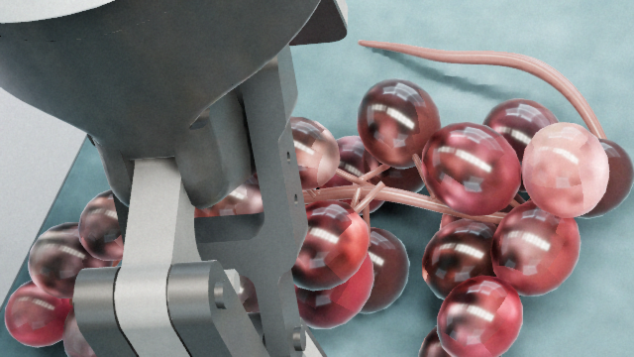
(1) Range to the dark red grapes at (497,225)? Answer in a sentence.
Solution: The dark red grapes at (497,225) sit 17.5 inches from the camera.
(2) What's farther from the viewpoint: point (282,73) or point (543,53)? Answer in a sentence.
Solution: In terms of distance to the camera, between point (282,73) and point (543,53) the larger belongs to point (543,53).
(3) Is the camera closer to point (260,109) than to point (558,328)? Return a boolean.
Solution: True
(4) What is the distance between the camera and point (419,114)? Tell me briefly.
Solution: Point (419,114) is at a depth of 17.5 inches.
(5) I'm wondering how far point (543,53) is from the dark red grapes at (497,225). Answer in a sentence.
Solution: The direct distance between the dark red grapes at (497,225) and point (543,53) works out to 2.3 inches.
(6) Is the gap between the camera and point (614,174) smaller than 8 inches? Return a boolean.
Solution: False
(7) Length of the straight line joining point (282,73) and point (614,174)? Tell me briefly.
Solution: Between point (282,73) and point (614,174), the distance is 4.2 inches.
